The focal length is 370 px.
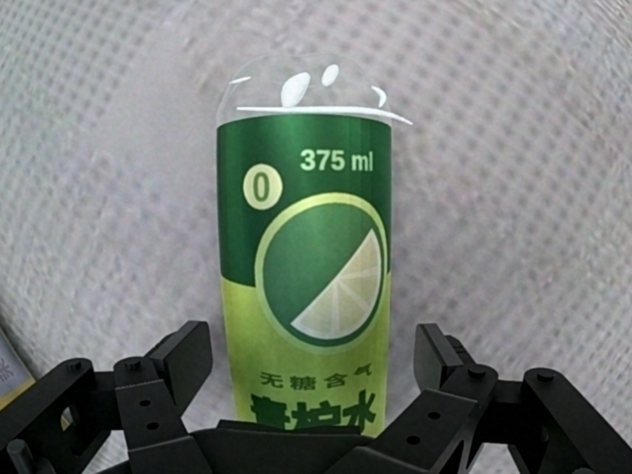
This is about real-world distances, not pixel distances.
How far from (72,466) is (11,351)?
0.163 metres

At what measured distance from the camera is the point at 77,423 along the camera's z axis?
84mm

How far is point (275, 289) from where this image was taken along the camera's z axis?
0.330ft

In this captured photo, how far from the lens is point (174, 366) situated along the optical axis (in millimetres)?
104

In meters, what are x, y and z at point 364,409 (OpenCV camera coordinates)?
(0.015, 0.057, 0.112)

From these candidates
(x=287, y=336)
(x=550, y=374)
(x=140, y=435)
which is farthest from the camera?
(x=287, y=336)

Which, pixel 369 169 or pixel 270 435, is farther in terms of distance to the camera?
pixel 369 169

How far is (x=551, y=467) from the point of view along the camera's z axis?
0.190 feet

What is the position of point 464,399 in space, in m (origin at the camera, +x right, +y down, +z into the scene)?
(0.030, 0.034, 0.067)

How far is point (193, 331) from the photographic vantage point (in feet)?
0.400

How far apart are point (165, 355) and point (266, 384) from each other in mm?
32

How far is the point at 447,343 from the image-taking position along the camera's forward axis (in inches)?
4.29

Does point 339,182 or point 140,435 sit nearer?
point 140,435

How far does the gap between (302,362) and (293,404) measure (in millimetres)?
15

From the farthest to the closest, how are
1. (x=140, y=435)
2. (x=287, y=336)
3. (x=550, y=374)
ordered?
(x=287, y=336)
(x=550, y=374)
(x=140, y=435)

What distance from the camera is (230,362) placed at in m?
0.122

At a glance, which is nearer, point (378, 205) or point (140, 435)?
point (140, 435)

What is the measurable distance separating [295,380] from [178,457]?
0.058 meters

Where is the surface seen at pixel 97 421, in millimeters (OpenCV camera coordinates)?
(-64, 53, 86)

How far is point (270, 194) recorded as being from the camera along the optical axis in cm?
9.7

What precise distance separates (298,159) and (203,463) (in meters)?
0.073

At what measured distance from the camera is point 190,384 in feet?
0.377

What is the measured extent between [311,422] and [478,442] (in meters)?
0.051
